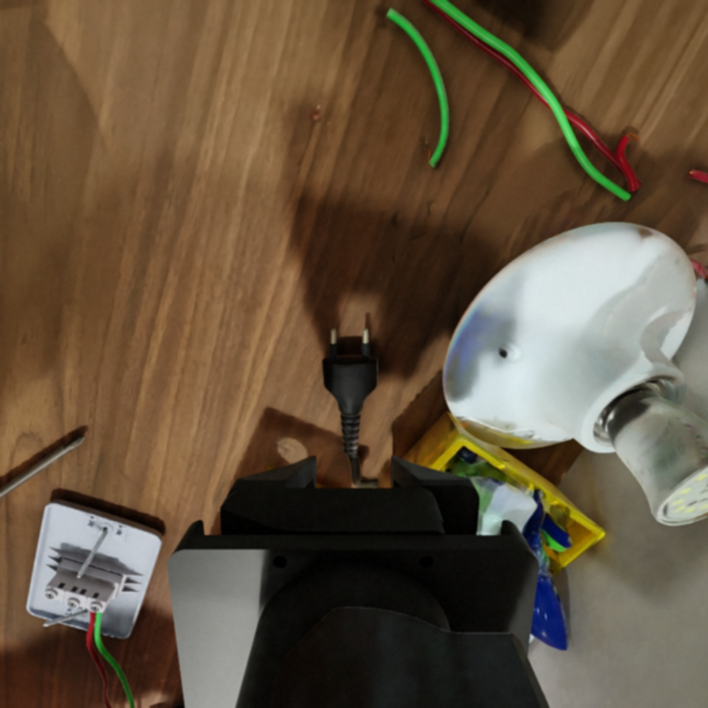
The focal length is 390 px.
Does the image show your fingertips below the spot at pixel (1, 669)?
No
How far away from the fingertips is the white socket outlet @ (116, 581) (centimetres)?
Roughly 21.8 cm
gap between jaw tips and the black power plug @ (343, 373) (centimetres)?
Roughly 5.2 cm
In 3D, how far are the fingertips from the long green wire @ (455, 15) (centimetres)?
Roughly 21.8 cm
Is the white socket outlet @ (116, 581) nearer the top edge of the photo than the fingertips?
No
